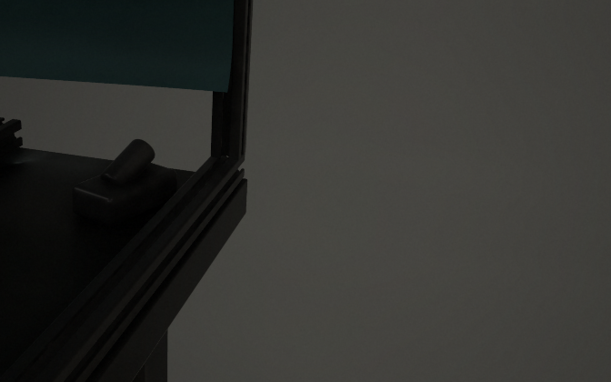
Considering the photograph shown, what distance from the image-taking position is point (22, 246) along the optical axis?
45.5 centimetres

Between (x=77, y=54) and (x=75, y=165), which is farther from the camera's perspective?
(x=75, y=165)

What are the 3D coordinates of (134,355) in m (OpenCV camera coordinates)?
(-0.082, 0.079, 0.389)

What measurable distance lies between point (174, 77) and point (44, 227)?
123 mm

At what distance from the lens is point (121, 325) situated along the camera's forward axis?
0.377 m

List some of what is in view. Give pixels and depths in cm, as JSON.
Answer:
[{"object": "dark grey block", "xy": [136, 192], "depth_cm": 49.3}]

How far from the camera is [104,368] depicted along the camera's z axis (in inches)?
13.98

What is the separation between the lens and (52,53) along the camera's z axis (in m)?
0.528

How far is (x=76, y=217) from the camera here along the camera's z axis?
1.625 ft

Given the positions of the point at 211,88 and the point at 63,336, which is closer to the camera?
the point at 63,336

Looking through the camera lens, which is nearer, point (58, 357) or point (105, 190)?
point (58, 357)

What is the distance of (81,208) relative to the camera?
49.0 centimetres

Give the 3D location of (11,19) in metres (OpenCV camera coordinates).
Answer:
(-0.191, -0.111, 0.528)

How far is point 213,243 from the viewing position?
50.7 centimetres

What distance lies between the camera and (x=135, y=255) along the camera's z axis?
0.422m

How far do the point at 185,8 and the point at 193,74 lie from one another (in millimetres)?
41

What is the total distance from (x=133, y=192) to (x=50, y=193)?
7.1 cm
